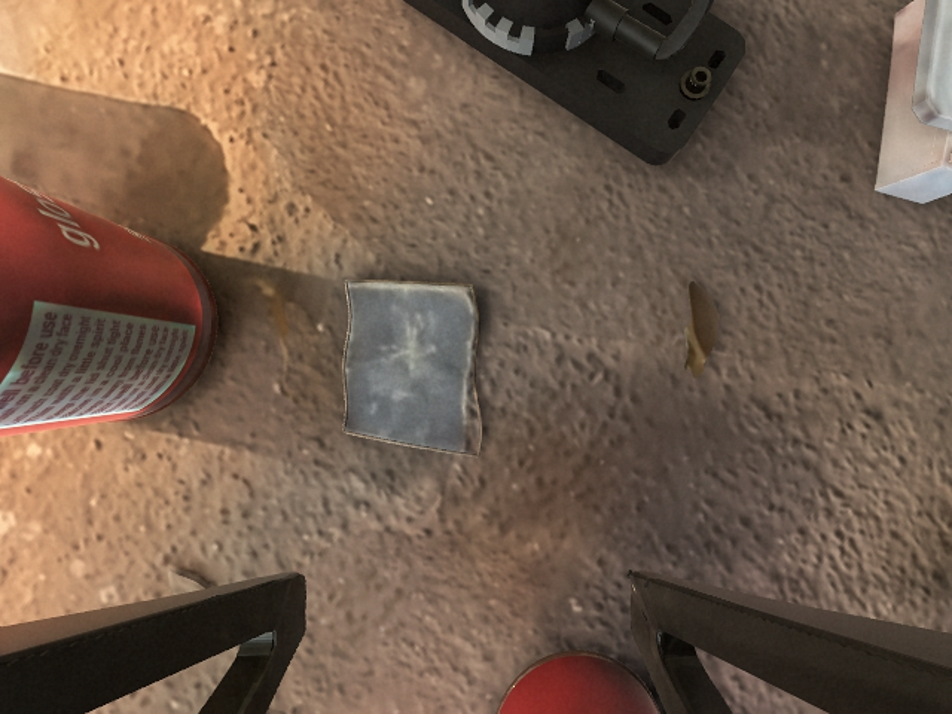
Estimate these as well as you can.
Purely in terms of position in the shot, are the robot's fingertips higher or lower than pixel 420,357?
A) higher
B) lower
B) lower
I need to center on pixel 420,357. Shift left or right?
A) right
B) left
B) left
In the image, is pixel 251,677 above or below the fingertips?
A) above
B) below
B) below
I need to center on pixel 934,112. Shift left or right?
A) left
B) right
B) right
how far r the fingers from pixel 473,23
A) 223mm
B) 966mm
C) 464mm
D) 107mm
A) 223mm
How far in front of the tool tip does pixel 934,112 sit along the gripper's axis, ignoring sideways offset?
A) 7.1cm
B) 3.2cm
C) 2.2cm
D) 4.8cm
D) 4.8cm
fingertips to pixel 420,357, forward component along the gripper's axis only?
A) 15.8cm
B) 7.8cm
B) 7.8cm
